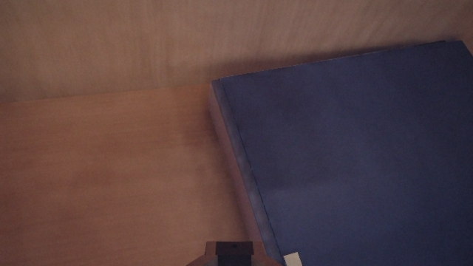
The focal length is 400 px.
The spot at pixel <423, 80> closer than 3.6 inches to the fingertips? no
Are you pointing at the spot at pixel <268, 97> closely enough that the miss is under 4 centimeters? no
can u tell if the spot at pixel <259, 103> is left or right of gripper right
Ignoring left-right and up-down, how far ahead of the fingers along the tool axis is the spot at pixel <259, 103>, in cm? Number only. 10.4
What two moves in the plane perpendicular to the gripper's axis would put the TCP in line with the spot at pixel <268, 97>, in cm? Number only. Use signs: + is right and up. (2.5, 7.0)
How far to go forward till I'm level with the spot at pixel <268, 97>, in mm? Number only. 109
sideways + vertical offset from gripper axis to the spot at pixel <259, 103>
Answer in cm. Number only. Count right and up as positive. (1.8, 6.6)
